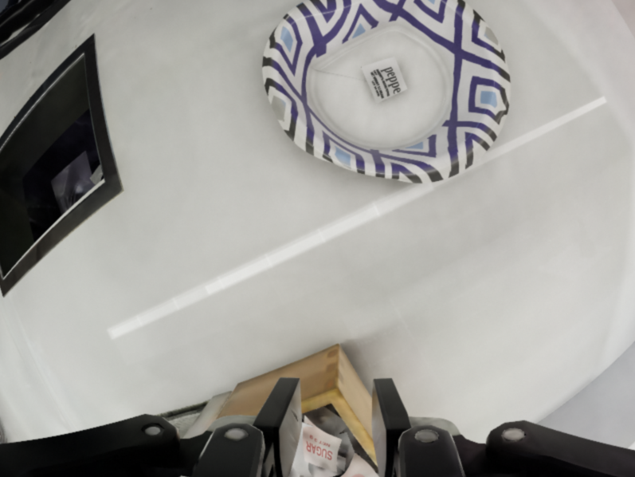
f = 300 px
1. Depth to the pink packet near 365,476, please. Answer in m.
0.158 m
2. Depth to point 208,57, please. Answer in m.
0.198 m
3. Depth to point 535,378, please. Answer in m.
0.198 m
